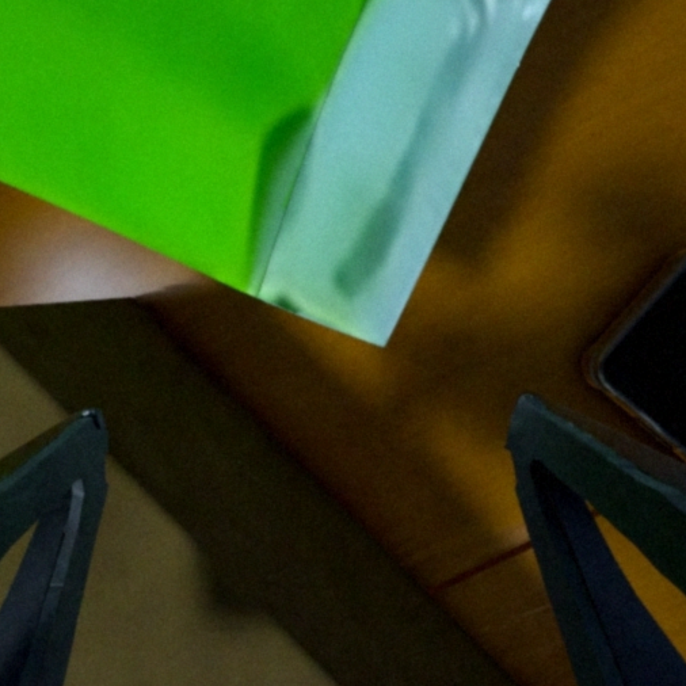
1. Point [255, 163] is how far from the camera (inches)? Return JSON.
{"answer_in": 4.4}
2. Of the two, point [425, 86] and point [41, 265], which one is farther back? Return JSON.
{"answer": "point [41, 265]"}
3. dist point [425, 86] to point [101, 426] (inches)? Return JSON.
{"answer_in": 4.4}
4. What's the distance from my viewpoint to point [467, 156] (inches)? Return JSON.
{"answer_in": 4.9}
